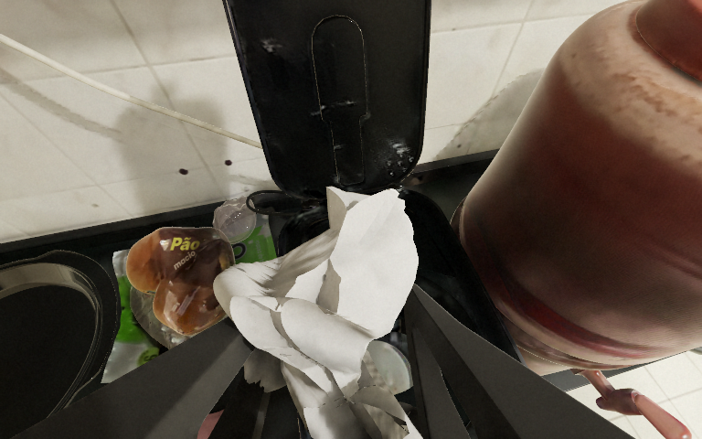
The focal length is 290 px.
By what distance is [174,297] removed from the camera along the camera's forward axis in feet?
1.275

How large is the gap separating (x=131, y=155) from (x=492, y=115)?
59.1 centimetres

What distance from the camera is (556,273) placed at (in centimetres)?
18.9

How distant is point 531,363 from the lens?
11.30 inches

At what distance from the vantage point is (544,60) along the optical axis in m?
0.453

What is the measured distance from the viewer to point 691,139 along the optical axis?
114mm

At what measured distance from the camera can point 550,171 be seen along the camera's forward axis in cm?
16.8

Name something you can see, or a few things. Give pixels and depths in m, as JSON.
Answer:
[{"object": "white paper towel", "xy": [306, 315], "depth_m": 0.067}]

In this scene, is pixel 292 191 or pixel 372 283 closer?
pixel 372 283

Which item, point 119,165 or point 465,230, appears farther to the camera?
point 119,165

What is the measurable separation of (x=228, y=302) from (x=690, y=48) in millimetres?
201

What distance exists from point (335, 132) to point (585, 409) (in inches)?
7.78

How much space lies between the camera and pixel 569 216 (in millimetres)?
165

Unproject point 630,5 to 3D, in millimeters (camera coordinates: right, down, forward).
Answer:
(164, -126, 168)

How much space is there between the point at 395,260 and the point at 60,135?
1.613ft

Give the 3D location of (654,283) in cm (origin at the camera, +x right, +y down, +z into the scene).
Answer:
(15.7, 3.3, 14.8)

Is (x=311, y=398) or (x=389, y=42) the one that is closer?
(x=311, y=398)

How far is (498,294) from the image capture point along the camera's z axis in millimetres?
243
